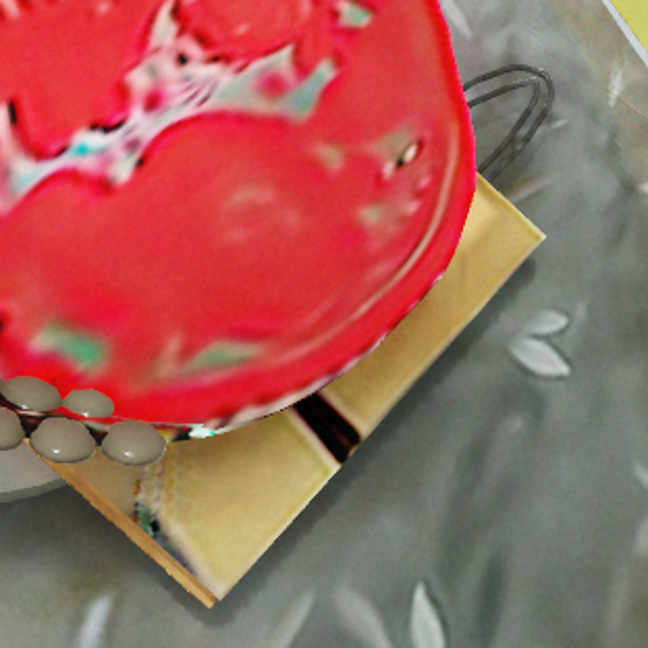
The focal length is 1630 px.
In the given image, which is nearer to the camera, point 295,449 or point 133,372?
point 133,372

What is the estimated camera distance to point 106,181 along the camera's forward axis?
2.171 ft

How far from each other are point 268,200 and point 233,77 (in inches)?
2.31

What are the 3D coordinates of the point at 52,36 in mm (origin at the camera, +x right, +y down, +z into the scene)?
(-113, -120, 673)

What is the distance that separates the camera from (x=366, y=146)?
69.5cm

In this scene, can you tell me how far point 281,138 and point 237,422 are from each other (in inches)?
5.23

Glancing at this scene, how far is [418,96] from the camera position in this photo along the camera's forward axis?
2.330 feet

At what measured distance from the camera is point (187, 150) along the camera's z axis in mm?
676

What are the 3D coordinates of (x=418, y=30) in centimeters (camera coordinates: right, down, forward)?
(4.2, -13.1, 72.3)

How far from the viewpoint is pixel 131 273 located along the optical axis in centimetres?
65.0

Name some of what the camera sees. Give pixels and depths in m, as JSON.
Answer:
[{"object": "red disc", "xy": [237, 23], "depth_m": 0.702}]

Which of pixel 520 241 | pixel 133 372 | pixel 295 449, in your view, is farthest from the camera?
pixel 520 241

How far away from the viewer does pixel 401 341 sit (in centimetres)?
76.0

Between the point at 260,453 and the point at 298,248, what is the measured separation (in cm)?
10.1

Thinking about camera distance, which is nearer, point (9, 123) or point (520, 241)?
point (9, 123)

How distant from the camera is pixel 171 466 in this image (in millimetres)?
701

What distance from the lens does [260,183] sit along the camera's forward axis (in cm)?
67.8

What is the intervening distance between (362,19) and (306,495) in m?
0.21
